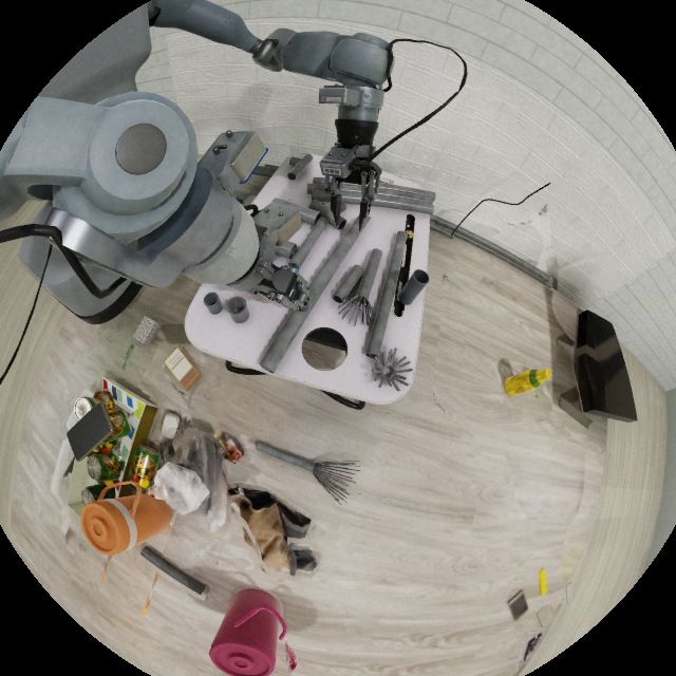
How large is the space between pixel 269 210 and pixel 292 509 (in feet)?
1.882

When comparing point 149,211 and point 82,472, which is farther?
point 82,472

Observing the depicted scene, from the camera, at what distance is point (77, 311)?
1.512 ft

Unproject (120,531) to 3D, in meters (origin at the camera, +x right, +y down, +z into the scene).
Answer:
(-0.373, 0.333, 0.259)

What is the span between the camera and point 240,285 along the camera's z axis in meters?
0.239

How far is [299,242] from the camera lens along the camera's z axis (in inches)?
19.37

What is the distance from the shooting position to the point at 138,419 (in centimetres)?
48.2

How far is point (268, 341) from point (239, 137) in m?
0.304

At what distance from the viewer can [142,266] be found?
0.132 meters

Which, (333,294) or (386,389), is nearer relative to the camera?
(386,389)

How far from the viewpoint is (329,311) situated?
0.446 m

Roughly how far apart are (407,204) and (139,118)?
1.914 ft

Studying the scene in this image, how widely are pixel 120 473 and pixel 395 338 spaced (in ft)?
2.290

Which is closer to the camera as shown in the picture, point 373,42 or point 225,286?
point 373,42

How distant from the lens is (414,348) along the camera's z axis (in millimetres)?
444

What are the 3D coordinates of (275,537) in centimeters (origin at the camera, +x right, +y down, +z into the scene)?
(-13.4, 42.3, 44.5)

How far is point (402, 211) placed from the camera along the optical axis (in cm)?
57.1
